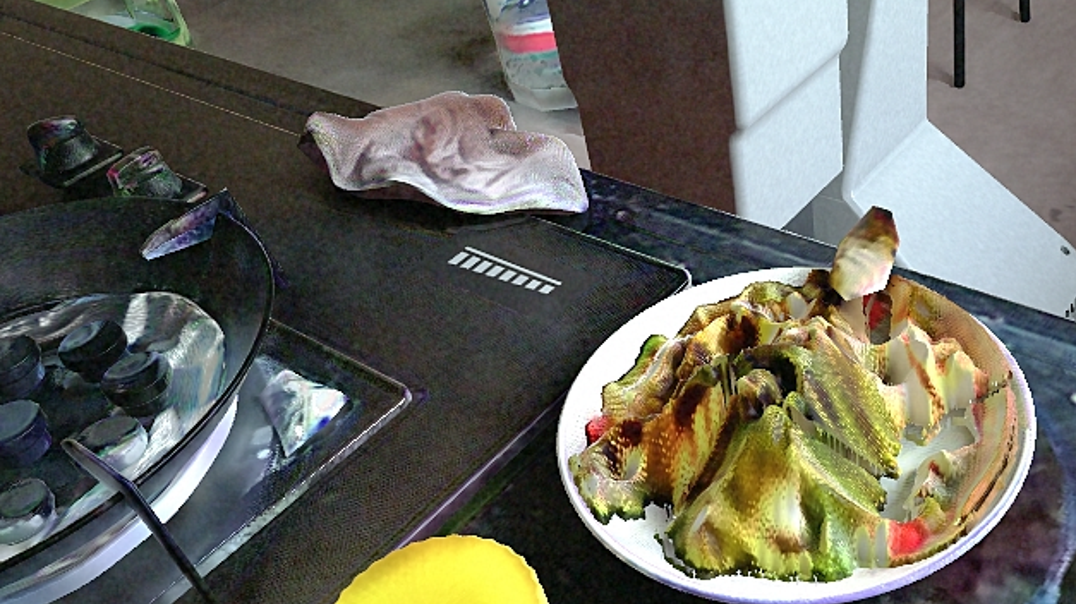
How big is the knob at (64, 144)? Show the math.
True span ~ 3.2 cm
Edge pixels: (54, 116), (73, 168)
Span in the image = sqrt((73 - 54)**2 + (168 - 116)**2) = 55 px
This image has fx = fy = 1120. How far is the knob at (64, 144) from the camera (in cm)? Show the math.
Depth = focal length * true span / span in the image = 1120 * 3.2 / 55 = 65.2 cm
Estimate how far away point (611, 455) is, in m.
0.409
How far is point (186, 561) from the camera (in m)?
0.385
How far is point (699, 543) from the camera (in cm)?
36.9
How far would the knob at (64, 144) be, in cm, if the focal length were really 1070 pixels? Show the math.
Depth = focal length * true span / span in the image = 1070 * 3.2 / 55 = 62.3 cm
